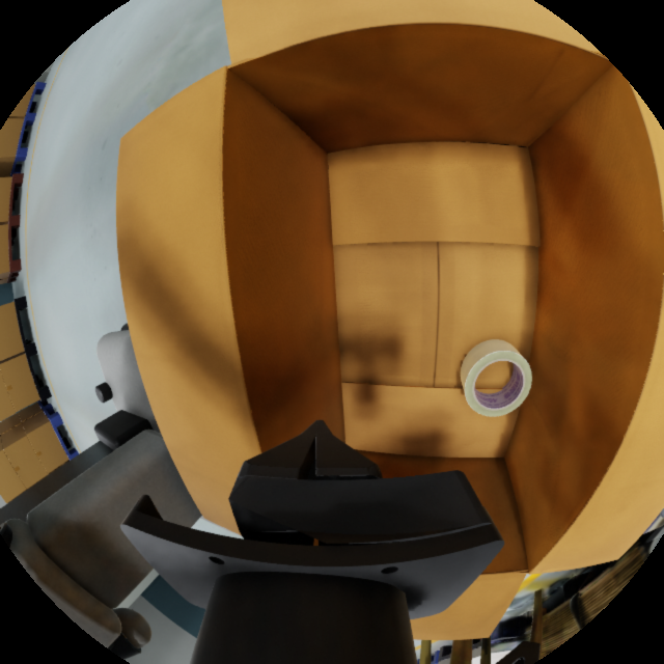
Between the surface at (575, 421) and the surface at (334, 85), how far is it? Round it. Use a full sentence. The distance of the surface at (334, 85) from the surface at (575, 421) is about 42cm.
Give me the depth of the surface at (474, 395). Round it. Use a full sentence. Relative to the camera, the surface at (474, 395) sits at a depth of 34cm.
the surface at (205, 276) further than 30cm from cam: no
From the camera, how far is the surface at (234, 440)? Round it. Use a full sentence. Looking through the camera, the surface at (234, 440) is about 22cm away.
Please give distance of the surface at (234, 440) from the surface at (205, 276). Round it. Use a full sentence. A string stretched from the surface at (234, 440) to the surface at (205, 276) would measure 15cm.
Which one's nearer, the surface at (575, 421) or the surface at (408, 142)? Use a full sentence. Comparing the surface at (575, 421) and the surface at (408, 142), the smaller distance from the camera belongs to the surface at (575, 421).
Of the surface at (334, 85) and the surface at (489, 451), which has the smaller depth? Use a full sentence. Of the surface at (334, 85) and the surface at (489, 451), the lower depth value goes to the surface at (334, 85).
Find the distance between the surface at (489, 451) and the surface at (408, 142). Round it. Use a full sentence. As the crow flies, the surface at (489, 451) to the surface at (408, 142) is 54cm.
